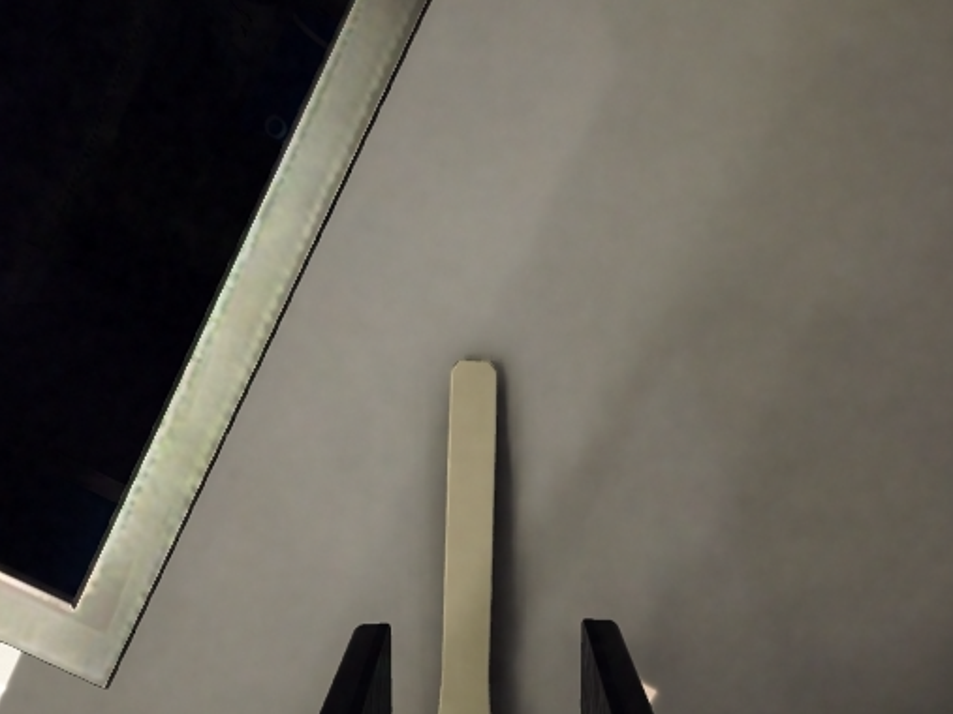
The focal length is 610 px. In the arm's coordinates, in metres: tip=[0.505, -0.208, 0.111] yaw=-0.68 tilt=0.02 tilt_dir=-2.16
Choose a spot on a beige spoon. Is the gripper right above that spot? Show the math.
Beige spoon: pixel (467, 562)
Spot straight below the gripper: (486, 589)
Error right in the picture ≈ -0.005 m
Error up in the picture ≈ 0.006 m
Picture right, in the arm's axes = (cos(yaw), sin(yaw)) = (cos(-0.68), sin(-0.68)) = (0.778, -0.629)
Picture up, in the arm's axes = (-sin(yaw), cos(yaw)) = (0.629, 0.778)
Move = error right × picture right + error up × picture up = -0.005 × (0.778, -0.629) + 0.006 × (0.629, 0.778) = (0.000, 0.008) m
New position = tip + move = (0.505, -0.208) + (0.000, 0.008) = (0.505, -0.200) m
Length of the move = √(0.000² + 0.008²) = 0.008 m
Lined up (within 0.02 m)? 0.008 < 0.02, so yes
